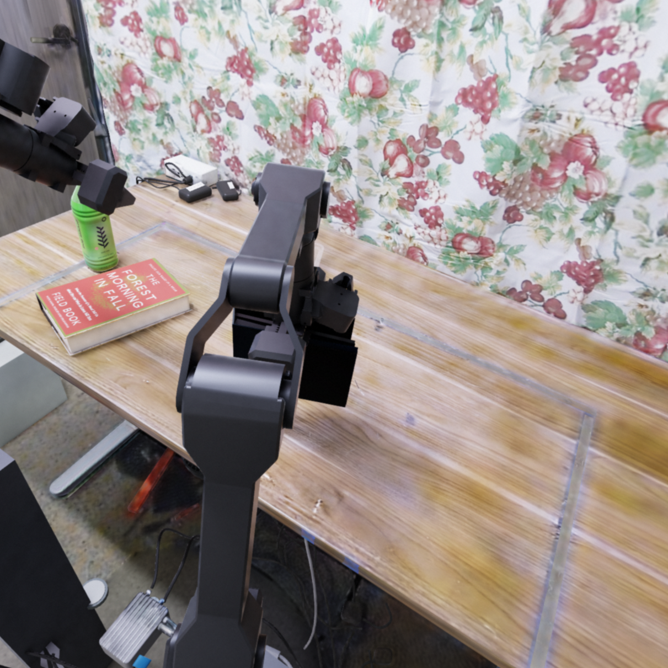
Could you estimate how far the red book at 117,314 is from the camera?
87.2 centimetres.
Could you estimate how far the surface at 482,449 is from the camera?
80.0 centimetres.
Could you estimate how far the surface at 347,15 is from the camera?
98.3 centimetres.
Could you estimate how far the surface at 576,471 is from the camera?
78.8 centimetres.
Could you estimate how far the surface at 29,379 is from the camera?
164.0 centimetres.
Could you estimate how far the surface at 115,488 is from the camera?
159.3 centimetres.
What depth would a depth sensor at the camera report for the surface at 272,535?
153.9 centimetres.
